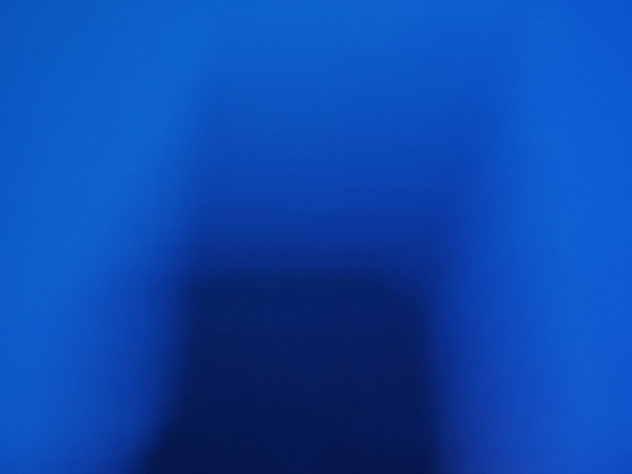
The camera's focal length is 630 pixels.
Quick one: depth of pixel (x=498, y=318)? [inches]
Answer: Estimated at 1.9 in.
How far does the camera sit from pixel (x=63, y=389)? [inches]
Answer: The camera is 1.8 in from pixel (x=63, y=389).
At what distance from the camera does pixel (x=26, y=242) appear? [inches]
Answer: I'd say 1.9 in.
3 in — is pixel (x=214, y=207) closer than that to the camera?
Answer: yep
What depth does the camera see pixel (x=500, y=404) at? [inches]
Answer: Somewhere near 1.8 in.
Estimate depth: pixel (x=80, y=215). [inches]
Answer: About 2.0 in from the camera.
